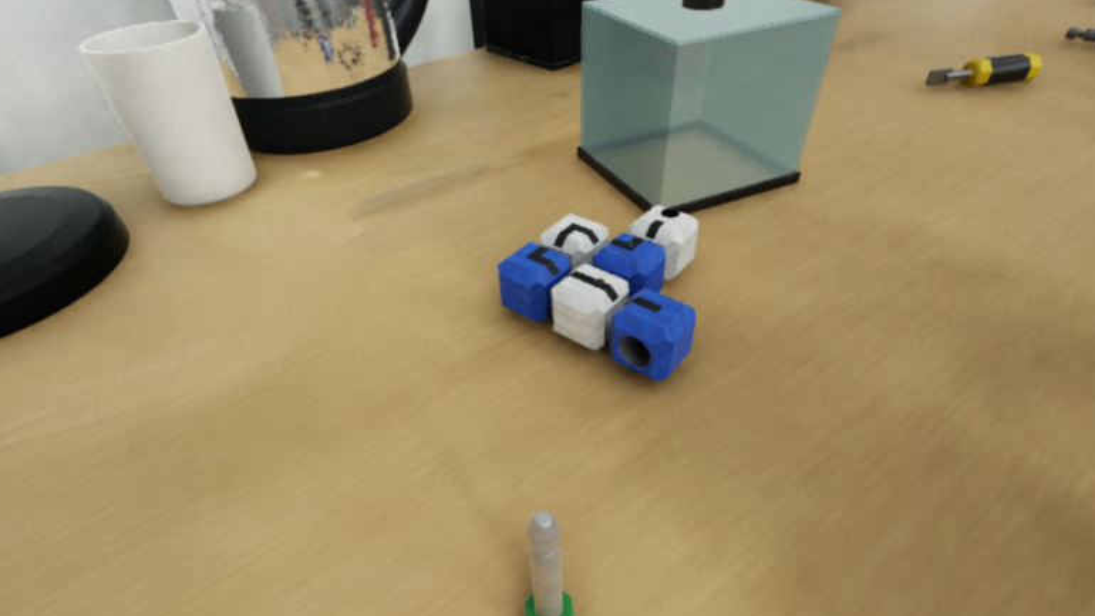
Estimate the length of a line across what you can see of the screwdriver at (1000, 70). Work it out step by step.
Real span ≈ 8.7 cm
Edges: (927, 78), (1042, 66)
Span in pixels = √((1042 - 927)² + (78 - 66)²) = 116 px
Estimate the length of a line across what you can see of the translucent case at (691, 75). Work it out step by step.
Real span ≈ 13.8 cm
Edges: (581, 72), (823, 79)
Span in pixels = √((823 - 581)² + (79 - 72)²) = 242 px
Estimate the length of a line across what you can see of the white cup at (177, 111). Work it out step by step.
Real span ≈ 6.4 cm
Edges: (125, 129), (228, 94)
Span in pixels = √((228 - 125)² + (129 - 94)²) = 109 px
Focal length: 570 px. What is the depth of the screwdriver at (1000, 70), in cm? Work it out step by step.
Depth = focal length × real span / span in pixels = 570 × 8.7 / 116 = 42.8 cm
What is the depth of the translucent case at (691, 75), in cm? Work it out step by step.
Depth = focal length × real span / span in pixels = 570 × 13.8 / 242 = 32.5 cm
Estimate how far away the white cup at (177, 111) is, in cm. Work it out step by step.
Depth = focal length × real span / span in pixels = 570 × 6.4 / 109 = 33.5 cm
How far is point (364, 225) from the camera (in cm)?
35.4
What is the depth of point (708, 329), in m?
0.265
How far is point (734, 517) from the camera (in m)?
0.194
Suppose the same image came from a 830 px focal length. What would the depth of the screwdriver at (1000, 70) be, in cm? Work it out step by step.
Depth = focal length × real span / span in pixels = 830 × 8.7 / 116 = 62.2 cm
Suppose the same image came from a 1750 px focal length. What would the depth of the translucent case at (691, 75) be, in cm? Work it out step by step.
Depth = focal length × real span / span in pixels = 1750 × 13.8 / 242 = 99.8 cm
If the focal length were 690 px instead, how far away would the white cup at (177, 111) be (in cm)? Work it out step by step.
Depth = focal length × real span / span in pixels = 690 × 6.4 / 109 = 40.5 cm
